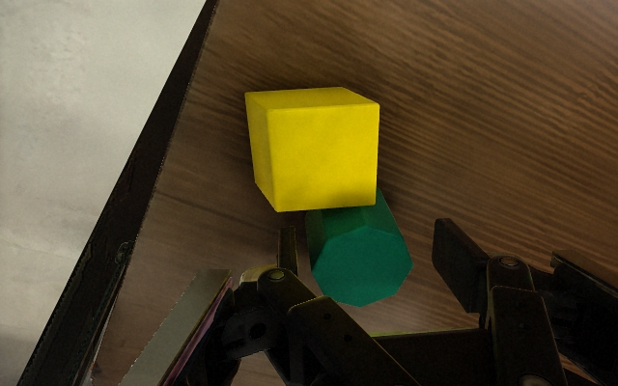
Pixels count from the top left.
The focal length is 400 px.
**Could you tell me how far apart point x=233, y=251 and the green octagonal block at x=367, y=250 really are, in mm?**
About 74 millimetres.

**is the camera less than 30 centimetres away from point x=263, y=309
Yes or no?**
Yes.

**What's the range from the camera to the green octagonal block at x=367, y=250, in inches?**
About 5.9 inches.

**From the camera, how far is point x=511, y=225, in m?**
About 0.200 metres.

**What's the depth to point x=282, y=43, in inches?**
About 5.9 inches.

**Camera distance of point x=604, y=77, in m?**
About 0.167 metres.

